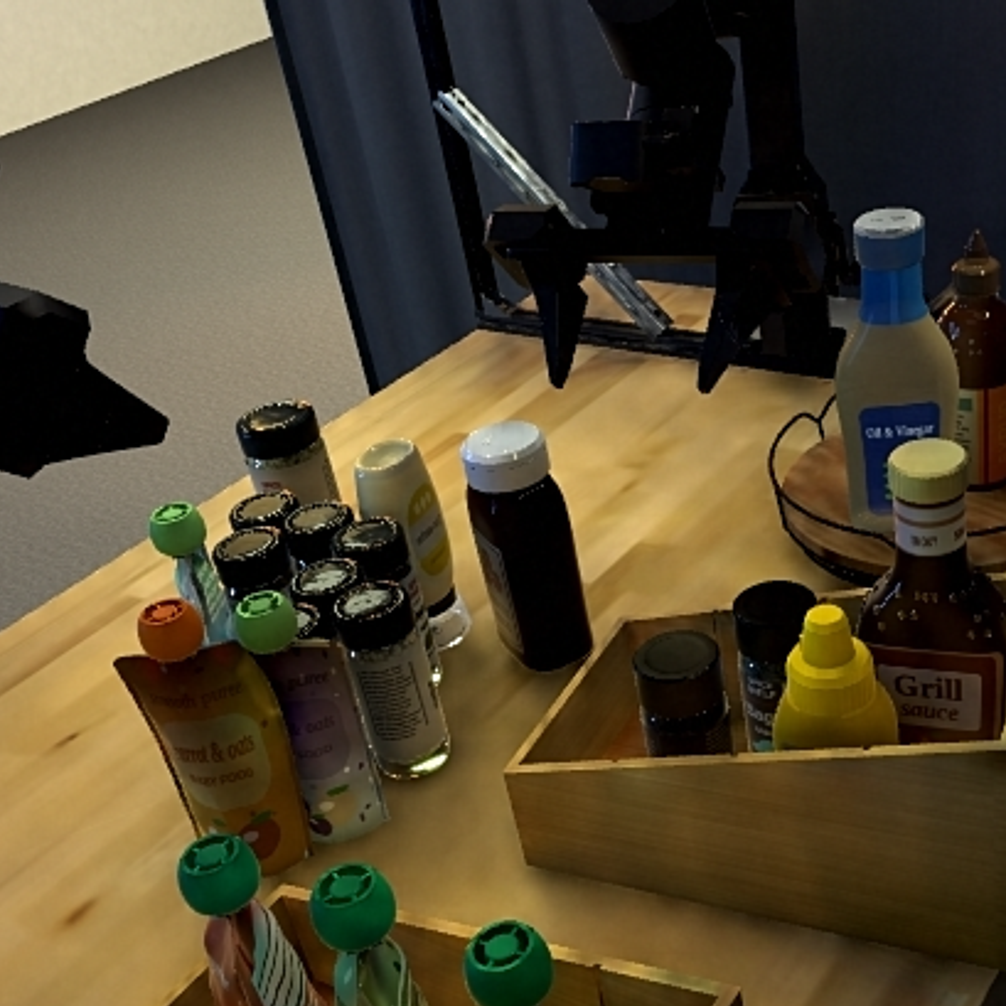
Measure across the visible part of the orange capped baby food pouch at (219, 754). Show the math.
Real span ≈ 6.9 cm
Opposite edges: (172, 778), (284, 723)
Span in pixels = √((284 − 172)² + (778 − 723)²) = 125 px
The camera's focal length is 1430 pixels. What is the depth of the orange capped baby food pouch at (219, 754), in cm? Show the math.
Depth = focal length × real span / span in pixels = 1430 × 6.9 / 125 = 78.9 cm
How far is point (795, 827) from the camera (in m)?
0.673
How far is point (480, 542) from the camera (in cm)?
89.4
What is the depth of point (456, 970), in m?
0.634
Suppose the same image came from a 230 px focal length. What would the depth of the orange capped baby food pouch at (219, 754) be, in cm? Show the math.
Depth = focal length × real span / span in pixels = 230 × 6.9 / 125 = 12.7 cm
